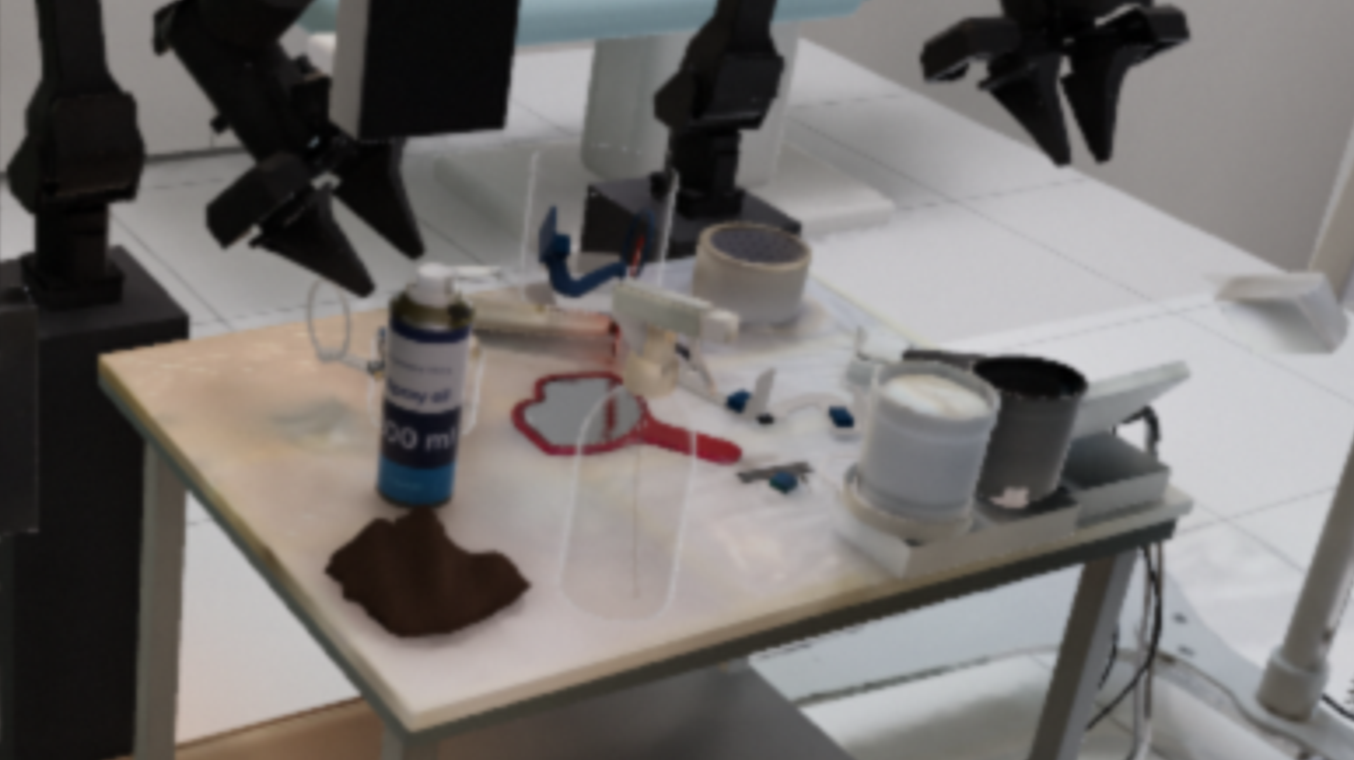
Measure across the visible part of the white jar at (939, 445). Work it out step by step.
Actual size ≈ 7.3 cm
Edges: (864, 426), (982, 456)
Size in the image = √((982 - 864)² + (456 - 426)²) = 122 px
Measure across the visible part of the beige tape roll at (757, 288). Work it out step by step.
Actual size ≈ 8.8 cm
Edges: (696, 259), (804, 286)
Size in the image = √((804 - 696)² + (286 - 259)²) = 111 px
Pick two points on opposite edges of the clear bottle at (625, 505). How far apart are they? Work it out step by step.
Actual size ≈ 6.7 cm
Edges: (570, 497), (685, 514)
Size in the image = √((685 - 570)² + (514 - 497)²) = 116 px
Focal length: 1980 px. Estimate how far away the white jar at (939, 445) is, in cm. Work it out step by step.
Depth = focal length × actual size / size in the image = 1980 × 7.3 / 122 = 118.5 cm
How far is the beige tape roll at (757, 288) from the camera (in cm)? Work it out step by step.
Depth = focal length × actual size / size in the image = 1980 × 8.8 / 111 = 157.0 cm
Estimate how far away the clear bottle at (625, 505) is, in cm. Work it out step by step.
Depth = focal length × actual size / size in the image = 1980 × 6.7 / 116 = 114.4 cm
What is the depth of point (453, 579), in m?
1.169
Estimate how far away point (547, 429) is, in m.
1.387
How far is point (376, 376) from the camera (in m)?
1.358
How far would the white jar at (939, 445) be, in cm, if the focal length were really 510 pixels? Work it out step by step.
Depth = focal length × actual size / size in the image = 510 × 7.3 / 122 = 30.5 cm
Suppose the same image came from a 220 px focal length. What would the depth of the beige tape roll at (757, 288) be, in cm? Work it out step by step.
Depth = focal length × actual size / size in the image = 220 × 8.8 / 111 = 17.4 cm
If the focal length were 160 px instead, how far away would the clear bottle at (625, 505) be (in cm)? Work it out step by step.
Depth = focal length × actual size / size in the image = 160 × 6.7 / 116 = 9.2 cm
